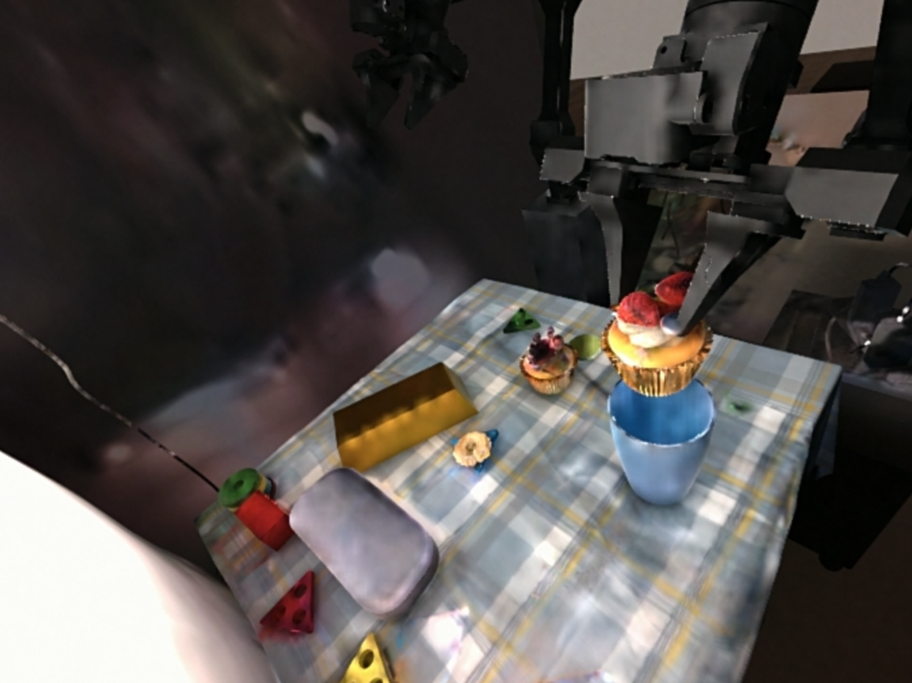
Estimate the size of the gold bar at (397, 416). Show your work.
Physical size ≈ 15.5 cm
Opposite edges: (337, 447), (463, 384)
Size in pixels = √((463 - 337)² + (447 - 384)²) = 141 px
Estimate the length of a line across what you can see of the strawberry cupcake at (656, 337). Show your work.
Physical size ≈ 7.5 cm
Opposite edges: (639, 285), (675, 393)
Size in pixels = √((675 - 639)² + (393 - 285)²) = 114 px
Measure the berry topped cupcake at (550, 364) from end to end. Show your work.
Physical size ≈ 6.6 cm
Opposite edges: (529, 343), (569, 384)
Size in pixels = √((569 - 529)² + (384 - 343)²) = 57 px
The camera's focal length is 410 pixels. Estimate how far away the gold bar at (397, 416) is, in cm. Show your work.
Distance = focal length · physical size / size in pixels = 410 · 15.5 / 141 = 45.1 cm
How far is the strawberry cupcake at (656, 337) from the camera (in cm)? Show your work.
Distance = focal length · physical size / size in pixels = 410 · 7.5 / 114 = 27.0 cm
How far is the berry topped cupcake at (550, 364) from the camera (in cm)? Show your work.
Distance = focal length · physical size / size in pixels = 410 · 6.6 / 57 = 47.5 cm
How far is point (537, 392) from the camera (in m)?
0.49
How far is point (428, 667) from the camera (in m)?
0.32
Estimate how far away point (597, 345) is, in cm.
52.1
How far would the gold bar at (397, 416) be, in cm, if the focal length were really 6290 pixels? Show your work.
Distance = focal length · physical size / size in pixels = 6290 · 15.5 / 141 = 691.5 cm
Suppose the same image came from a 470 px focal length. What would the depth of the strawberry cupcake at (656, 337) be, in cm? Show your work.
Distance = focal length · physical size / size in pixels = 470 · 7.5 / 114 = 30.9 cm
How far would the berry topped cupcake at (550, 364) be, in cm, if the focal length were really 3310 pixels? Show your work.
Distance = focal length · physical size / size in pixels = 3310 · 6.6 / 57 = 383.3 cm
